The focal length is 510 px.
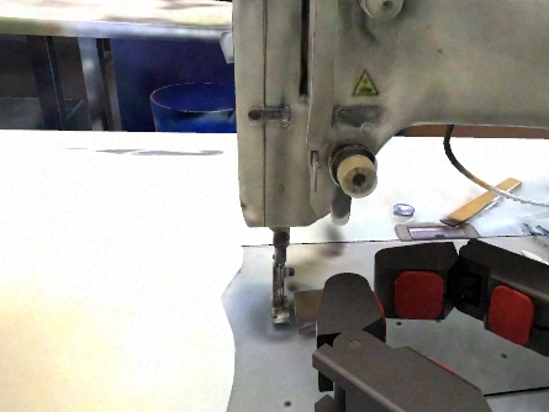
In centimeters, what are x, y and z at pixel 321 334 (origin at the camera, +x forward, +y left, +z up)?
(25.8, -2.6, -6.4)

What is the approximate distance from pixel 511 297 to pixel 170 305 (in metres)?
0.226

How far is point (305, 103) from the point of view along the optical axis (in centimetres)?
26.8

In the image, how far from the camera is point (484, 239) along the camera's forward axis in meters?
0.453

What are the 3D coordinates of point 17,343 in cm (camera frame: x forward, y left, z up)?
(34.3, 14.1, -7.9)

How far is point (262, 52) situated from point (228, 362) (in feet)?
0.622

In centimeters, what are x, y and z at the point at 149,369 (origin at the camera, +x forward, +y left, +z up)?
(32.4, 6.6, -9.4)

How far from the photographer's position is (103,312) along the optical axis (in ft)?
1.198

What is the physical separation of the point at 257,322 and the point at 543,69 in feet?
0.812

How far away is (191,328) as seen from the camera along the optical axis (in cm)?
35.8

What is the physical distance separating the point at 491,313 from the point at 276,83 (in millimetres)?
183

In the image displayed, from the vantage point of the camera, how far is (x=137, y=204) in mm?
490

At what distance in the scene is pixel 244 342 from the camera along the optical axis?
35.3 centimetres

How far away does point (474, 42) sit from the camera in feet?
0.816

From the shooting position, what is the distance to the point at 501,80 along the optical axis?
258 mm

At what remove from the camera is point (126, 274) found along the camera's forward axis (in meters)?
0.401
